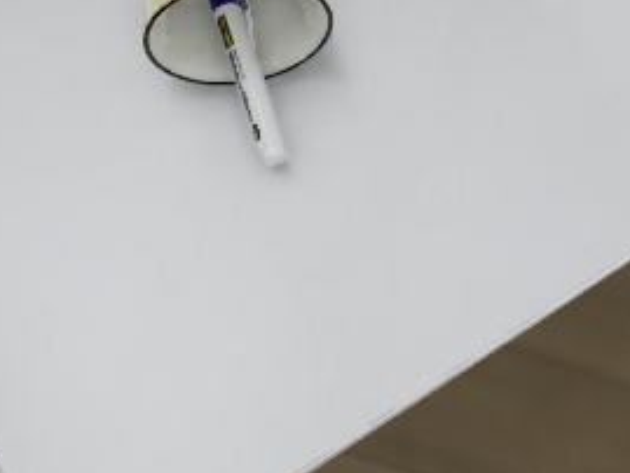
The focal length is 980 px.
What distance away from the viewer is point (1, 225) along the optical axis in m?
0.512

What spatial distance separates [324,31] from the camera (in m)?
0.513

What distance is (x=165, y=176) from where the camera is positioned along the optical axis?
0.526m

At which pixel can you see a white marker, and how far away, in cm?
(261, 106), 52.0 cm

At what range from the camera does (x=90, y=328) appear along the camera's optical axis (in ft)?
1.634

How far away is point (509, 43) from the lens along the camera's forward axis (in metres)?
0.569

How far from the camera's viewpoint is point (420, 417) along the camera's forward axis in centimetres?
122.0

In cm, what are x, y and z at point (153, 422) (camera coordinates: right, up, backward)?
(-7.5, -8.7, -48.5)

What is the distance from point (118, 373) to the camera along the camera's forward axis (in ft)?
1.614

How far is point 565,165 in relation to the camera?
54.5 cm

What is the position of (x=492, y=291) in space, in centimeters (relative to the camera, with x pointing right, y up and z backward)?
(9.4, -2.9, -51.8)
